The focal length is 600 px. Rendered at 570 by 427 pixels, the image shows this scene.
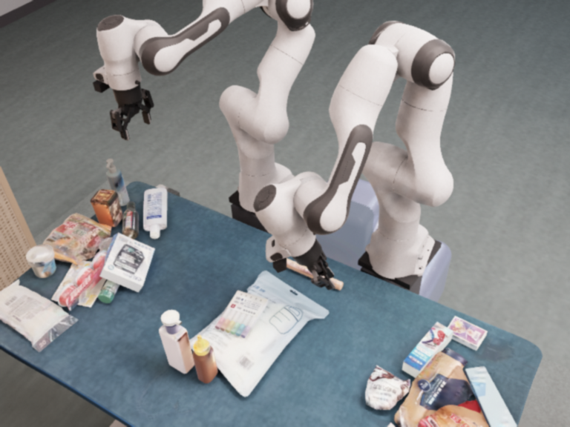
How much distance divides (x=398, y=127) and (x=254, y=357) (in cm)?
68.0

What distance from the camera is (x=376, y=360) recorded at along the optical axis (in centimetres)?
154.5

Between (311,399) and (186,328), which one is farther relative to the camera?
(186,328)

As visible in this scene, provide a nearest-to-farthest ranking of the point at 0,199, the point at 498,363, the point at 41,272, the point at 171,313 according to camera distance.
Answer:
the point at 171,313, the point at 498,363, the point at 41,272, the point at 0,199

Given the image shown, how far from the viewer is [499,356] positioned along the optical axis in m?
1.542

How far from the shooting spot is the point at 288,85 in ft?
5.660

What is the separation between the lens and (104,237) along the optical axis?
1877 mm

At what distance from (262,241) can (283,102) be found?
0.437 metres

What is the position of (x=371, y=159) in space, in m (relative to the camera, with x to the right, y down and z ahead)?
(0.222, -0.138, 1.545)

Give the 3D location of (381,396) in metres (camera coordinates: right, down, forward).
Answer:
(0.230, 0.436, 1.430)

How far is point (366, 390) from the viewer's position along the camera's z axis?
145.5 cm

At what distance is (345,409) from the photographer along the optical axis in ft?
4.754

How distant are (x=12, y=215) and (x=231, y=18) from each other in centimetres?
149.9

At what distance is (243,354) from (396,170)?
606 millimetres

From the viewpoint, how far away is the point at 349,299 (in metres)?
1.693

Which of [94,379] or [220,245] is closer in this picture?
[94,379]

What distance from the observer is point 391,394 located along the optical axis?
1.430 m
